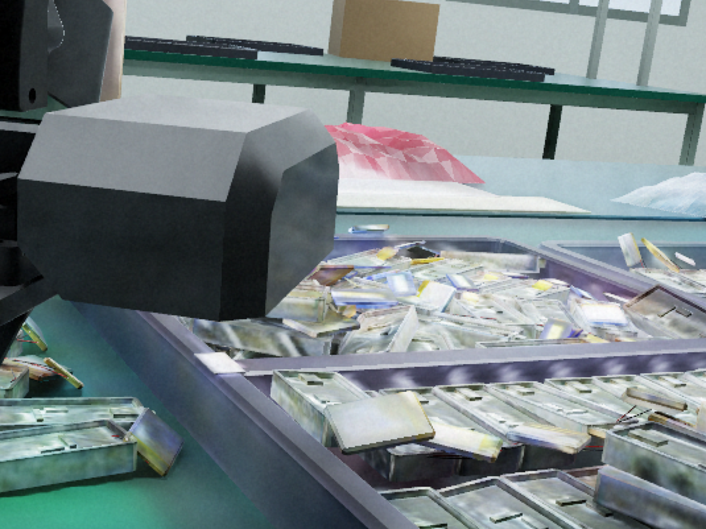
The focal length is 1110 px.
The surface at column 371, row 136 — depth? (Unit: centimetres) 126.7
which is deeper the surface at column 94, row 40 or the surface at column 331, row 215 surface at column 94, row 40
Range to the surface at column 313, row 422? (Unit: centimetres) 35.2
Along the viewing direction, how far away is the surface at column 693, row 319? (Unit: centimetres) 56.2
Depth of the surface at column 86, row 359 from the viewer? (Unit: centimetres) 47.8
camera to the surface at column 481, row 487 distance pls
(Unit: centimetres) 34.3
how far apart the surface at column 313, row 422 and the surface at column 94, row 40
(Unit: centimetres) 14.7
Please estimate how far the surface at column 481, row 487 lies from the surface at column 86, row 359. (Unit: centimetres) 20.8
